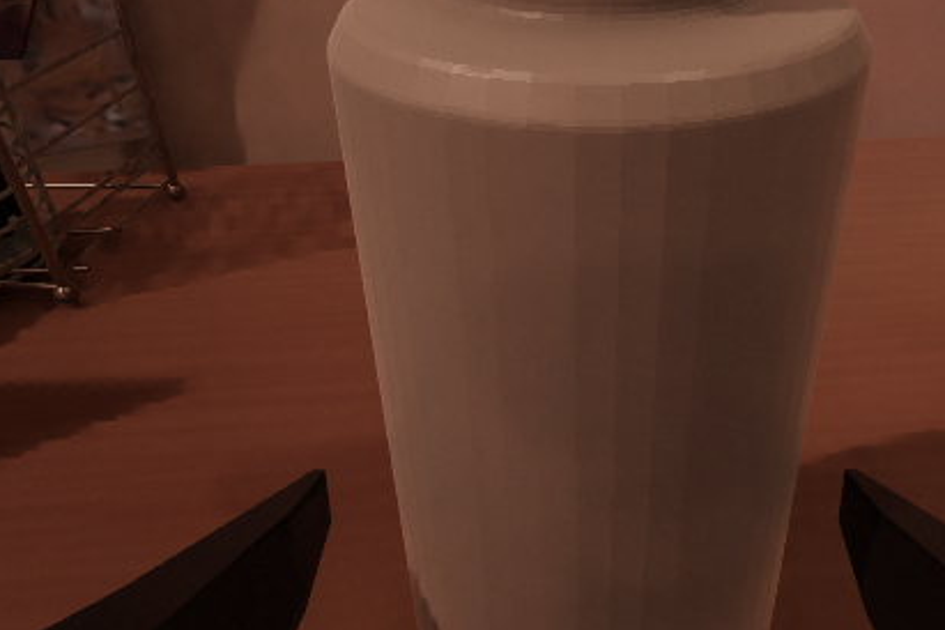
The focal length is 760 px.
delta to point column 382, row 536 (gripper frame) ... 5.2 centimetres to the left / 5.0 centimetres down / 5.5 centimetres forward
